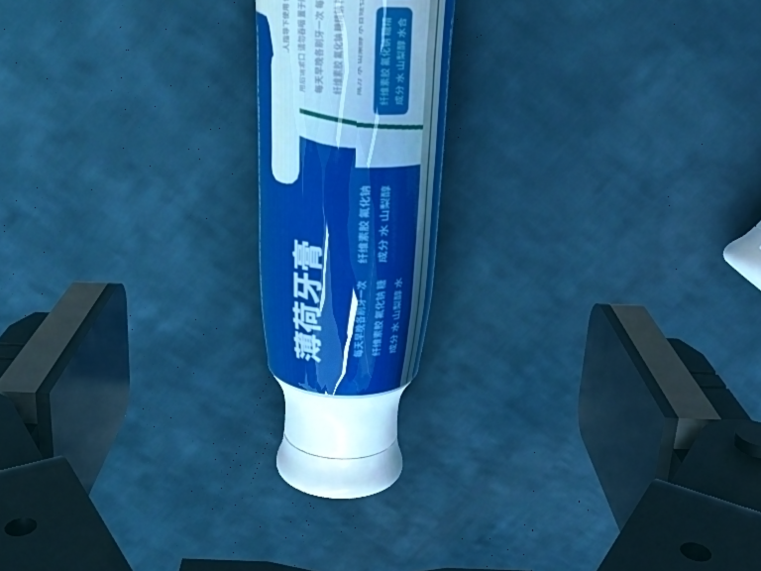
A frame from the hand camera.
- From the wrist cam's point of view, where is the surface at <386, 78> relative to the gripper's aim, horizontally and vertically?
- 0.6 cm to the right / 2.8 cm up
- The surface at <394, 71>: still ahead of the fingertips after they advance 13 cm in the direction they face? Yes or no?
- no
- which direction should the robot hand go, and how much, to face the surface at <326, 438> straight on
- 0.8 cm to the left / 5.6 cm down
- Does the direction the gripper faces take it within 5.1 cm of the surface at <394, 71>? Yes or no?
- yes
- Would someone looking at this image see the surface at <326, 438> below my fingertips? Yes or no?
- yes
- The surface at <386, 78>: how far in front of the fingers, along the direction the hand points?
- around 7.2 cm
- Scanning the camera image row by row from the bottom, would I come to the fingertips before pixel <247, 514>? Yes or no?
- no
